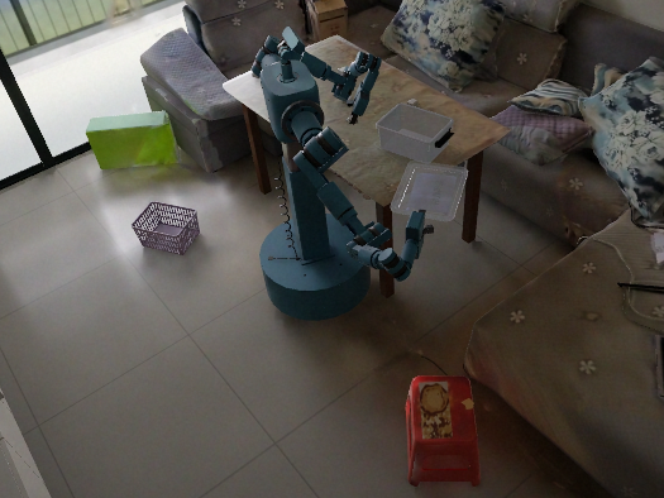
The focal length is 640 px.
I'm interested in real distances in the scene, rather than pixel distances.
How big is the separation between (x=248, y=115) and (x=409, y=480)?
2138 millimetres

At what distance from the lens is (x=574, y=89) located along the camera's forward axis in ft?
12.138

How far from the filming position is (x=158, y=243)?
3.723 m

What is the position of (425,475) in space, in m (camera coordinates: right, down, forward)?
(0.375, 0.910, 2.581)

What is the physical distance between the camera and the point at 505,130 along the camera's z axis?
9.981 ft

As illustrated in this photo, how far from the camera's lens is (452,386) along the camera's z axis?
8.626 ft

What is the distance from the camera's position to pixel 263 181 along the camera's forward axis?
13.099 feet

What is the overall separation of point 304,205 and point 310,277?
0.381 m

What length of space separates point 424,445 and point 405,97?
1768 mm

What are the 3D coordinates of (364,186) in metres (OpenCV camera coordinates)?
(0.145, -0.277, 2.853)

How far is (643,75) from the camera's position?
3321 millimetres

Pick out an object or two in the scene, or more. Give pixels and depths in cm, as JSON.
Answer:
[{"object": "purple basket", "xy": [186, 236], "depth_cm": 370.7}, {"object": "clear plastic lid", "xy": [439, 197], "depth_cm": 232.1}, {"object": "clear plastic box", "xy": [395, 133], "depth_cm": 289.8}, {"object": "small red plastic stool", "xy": [442, 403], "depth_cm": 257.4}, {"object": "purple quilted cushion", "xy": [525, 142], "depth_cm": 339.3}]

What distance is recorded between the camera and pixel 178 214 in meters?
3.830

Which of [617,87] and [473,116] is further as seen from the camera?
[617,87]

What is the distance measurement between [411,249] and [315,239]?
107.0cm

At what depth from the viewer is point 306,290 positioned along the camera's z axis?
3.072 m

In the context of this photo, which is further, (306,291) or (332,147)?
(306,291)
